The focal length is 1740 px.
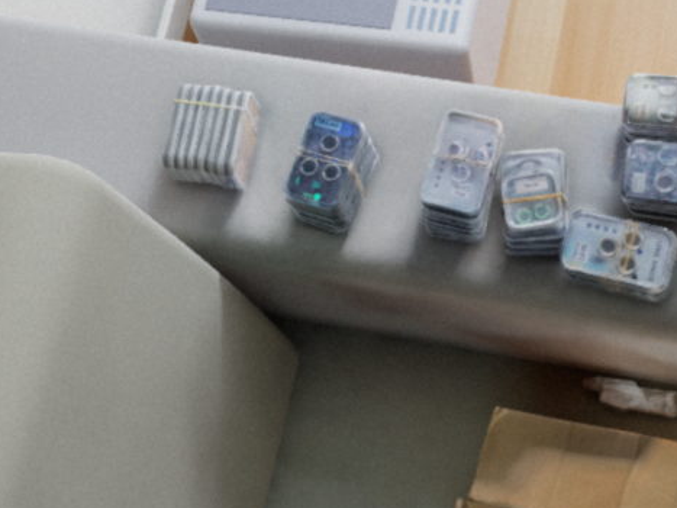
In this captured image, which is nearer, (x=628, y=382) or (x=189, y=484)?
(x=189, y=484)

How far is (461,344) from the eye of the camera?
1.789 meters

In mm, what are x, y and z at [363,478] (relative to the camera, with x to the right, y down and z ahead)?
(25, 227, 1769)

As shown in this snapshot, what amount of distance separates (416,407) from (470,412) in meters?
0.055

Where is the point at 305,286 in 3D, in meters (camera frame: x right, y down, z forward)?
(-0.032, 0.032, 1.694)

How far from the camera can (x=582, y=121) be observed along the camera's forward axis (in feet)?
5.268

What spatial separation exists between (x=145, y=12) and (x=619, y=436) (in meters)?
1.018

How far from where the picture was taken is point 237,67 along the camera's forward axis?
168.2cm

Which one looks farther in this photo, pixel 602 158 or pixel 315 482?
pixel 315 482

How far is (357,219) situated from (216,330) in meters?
0.169

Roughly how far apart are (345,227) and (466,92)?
17.1cm

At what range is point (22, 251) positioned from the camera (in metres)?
1.430

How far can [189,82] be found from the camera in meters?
1.687

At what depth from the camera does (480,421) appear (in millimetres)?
1773

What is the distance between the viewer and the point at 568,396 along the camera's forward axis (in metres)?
1.769

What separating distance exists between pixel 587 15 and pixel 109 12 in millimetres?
660

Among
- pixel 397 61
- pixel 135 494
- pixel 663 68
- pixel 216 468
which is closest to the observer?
pixel 135 494

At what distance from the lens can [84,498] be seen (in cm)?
146.2

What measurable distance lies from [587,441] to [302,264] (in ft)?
1.036

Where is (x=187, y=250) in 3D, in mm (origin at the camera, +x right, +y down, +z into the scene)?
(-138, -3, 1596)

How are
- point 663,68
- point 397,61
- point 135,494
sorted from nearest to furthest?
point 135,494 → point 397,61 → point 663,68

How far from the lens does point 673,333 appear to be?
157.0 cm

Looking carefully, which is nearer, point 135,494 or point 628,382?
point 135,494
